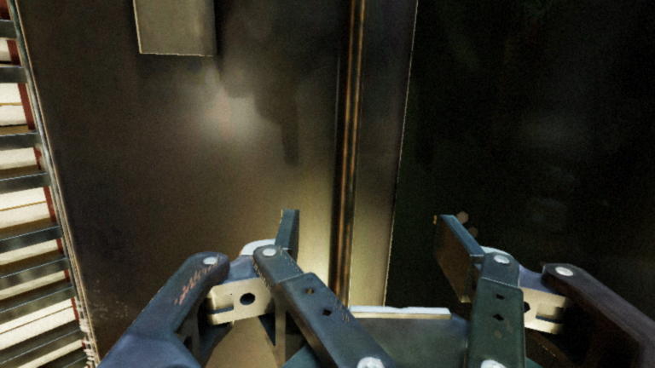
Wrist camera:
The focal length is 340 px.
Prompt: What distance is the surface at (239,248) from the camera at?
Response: 0.208m

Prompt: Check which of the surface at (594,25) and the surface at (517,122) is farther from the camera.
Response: the surface at (517,122)

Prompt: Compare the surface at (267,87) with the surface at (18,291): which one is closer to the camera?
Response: the surface at (267,87)

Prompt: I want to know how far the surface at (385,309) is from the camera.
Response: 0.094m

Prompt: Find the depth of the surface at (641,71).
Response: 0.125m

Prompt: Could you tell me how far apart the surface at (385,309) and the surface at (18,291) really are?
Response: 0.298m

